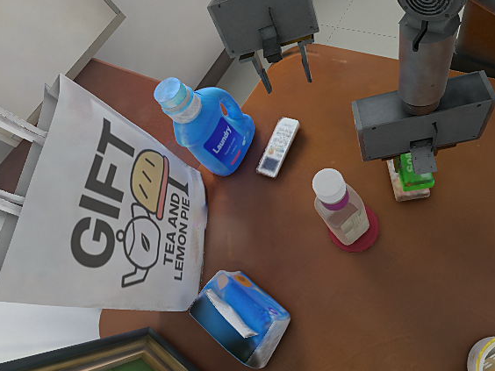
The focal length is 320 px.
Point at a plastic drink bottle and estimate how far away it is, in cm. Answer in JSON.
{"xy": [339, 214], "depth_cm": 44.0}
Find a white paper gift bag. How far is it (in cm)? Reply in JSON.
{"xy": [146, 247], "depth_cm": 49.5}
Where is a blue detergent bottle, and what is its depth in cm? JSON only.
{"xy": [192, 131], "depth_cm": 56.4}
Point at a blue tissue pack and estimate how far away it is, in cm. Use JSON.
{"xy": [256, 332], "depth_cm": 46.7}
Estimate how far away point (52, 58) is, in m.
1.060
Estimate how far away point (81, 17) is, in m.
1.090
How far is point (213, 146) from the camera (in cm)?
60.7
